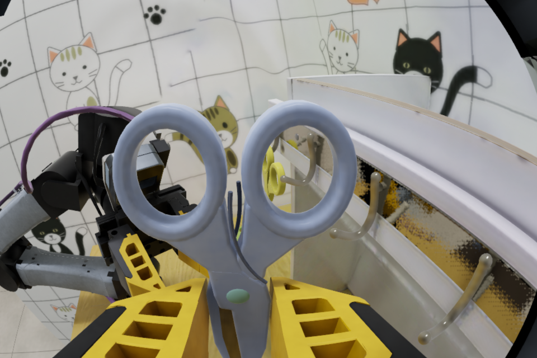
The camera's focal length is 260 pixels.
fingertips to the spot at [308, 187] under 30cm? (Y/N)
Y

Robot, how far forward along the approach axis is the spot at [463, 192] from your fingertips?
1.0cm

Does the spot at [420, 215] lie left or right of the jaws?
right

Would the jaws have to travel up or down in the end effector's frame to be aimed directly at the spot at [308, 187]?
down

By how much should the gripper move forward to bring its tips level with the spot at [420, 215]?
2.4cm

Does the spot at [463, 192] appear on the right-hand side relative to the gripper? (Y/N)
Y

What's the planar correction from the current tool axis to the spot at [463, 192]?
10.4cm to the right, 3.3cm up

